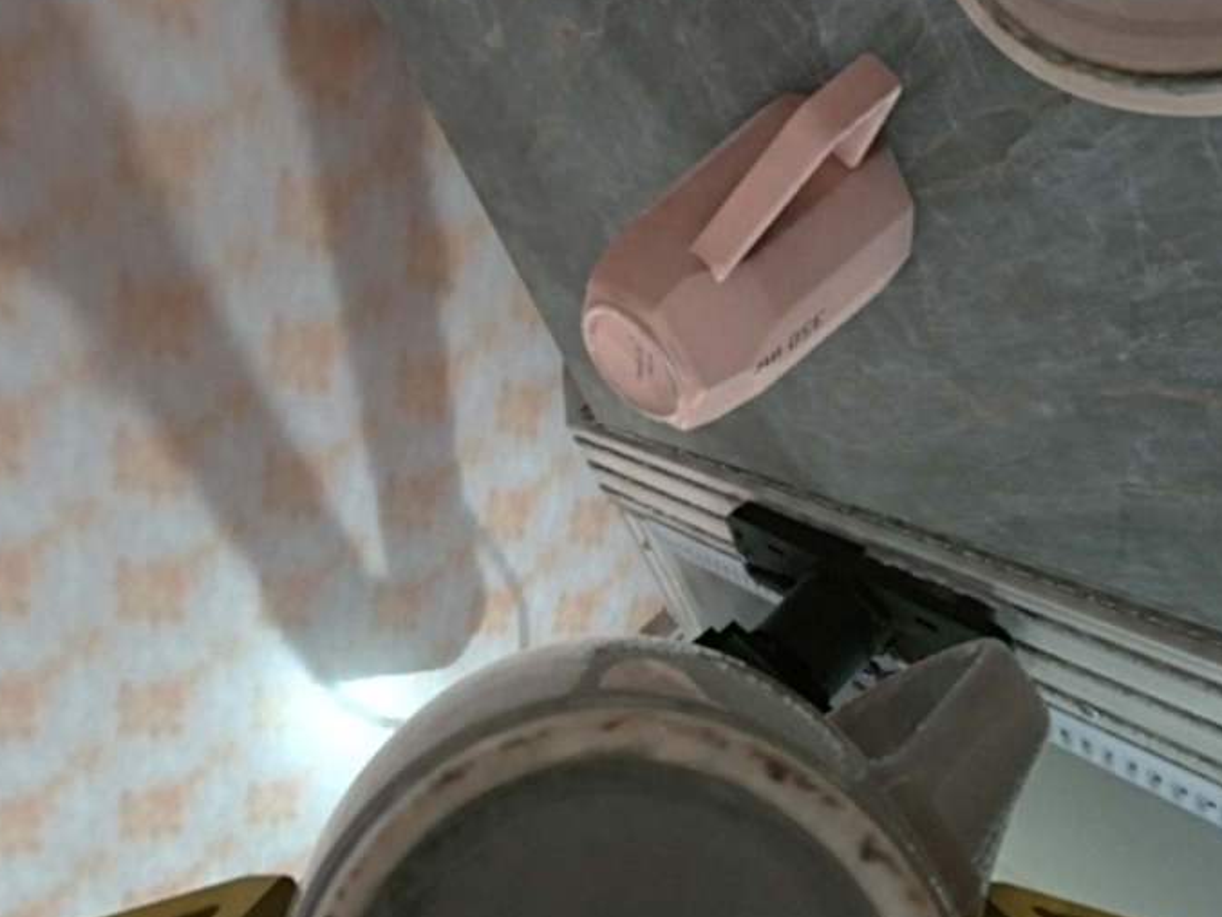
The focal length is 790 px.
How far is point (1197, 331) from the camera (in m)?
0.243
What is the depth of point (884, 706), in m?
0.145
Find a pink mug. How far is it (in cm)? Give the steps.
Pixel: (808, 223)
Opposite edges: (696, 164), (834, 327)
Size in the image = sqrt((834 - 696)^2 + (327 - 164)^2) = 214 px
Actual size: about 7.7 cm
Depth = focal length * actual size / size in the image = 790 * 7.7 / 214 = 28.4 cm
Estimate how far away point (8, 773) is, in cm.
55.1
